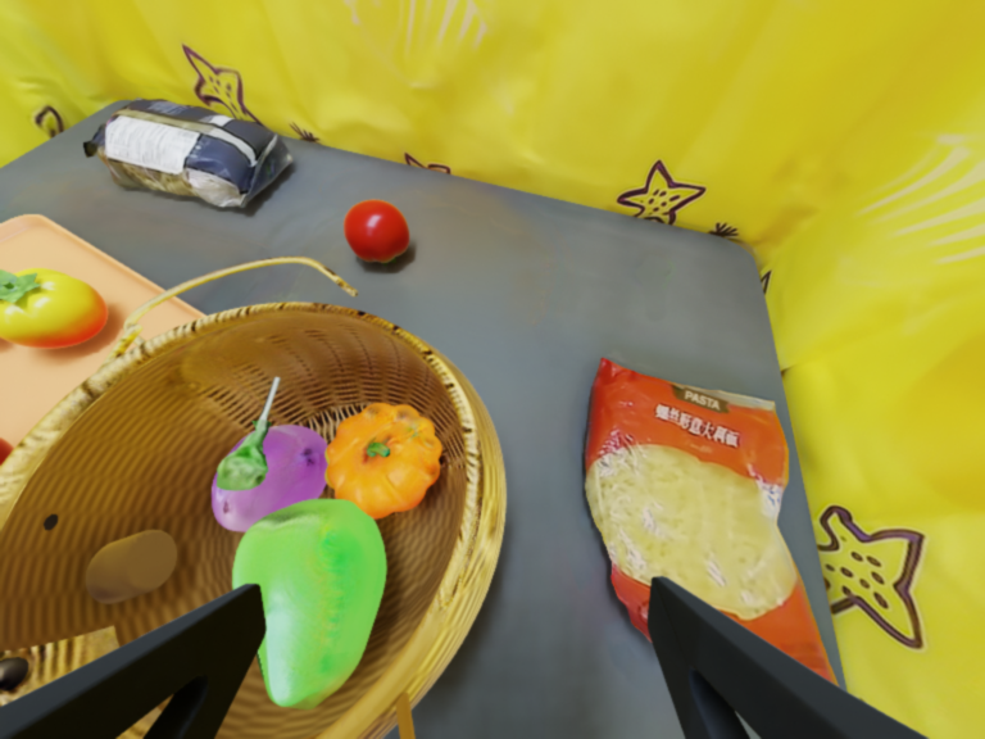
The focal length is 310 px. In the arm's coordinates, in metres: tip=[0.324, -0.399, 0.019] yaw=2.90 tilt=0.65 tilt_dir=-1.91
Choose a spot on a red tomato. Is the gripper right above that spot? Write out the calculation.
Red tomato: pixel (381, 222)
Spot straight below the gripper: (459, 572)
Offset right in the image ≈ -0.099 m
Offset up in the image ≈ 0.309 m
Image right, in the arm's axes = (cos(yaw), sin(yaw)) = (cos(2.90), sin(2.90)) = (-0.971, 0.239)
Image up, in the arm's axes = (-sin(yaw), cos(yaw)) = (-0.239, -0.971)
Move = offset right · image right + offset up · image up = -0.099 · (-0.971, 0.239) + 0.309 · (-0.239, -0.971) = (0.022, -0.324) m
Goal = tip + move = (0.324, -0.399) + (0.022, -0.324) = (0.346, -0.723) m
Length of the move = √(0.022² + (-0.324)²) = 0.325 m
Lined up (within 0.02 m)? 0.325 ≥ 0.02, so no
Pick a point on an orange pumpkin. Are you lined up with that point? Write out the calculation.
Orange pumpkin: pixel (381, 453)
Spot straight below the gripper: (459, 572)
Offset right in the image ≈ -0.052 m
Offset up in the image ≈ 0.058 m
Image right, in the arm's axes = (cos(yaw), sin(yaw)) = (cos(2.90), sin(2.90)) = (-0.971, 0.239)
Image up, in the arm's axes = (-sin(yaw), cos(yaw)) = (-0.239, -0.971)
Move = offset right · image right + offset up · image up = -0.052 · (-0.971, 0.239) + 0.058 · (-0.239, -0.971) = (0.037, -0.069) m
Goal = tip + move = (0.324, -0.399) + (0.037, -0.069) = (0.361, -0.468) m
Length of the move = √(0.037² + (-0.069)²) = 0.078 m
Lined up (within 0.02 m)? 0.078 ≥ 0.02, so no
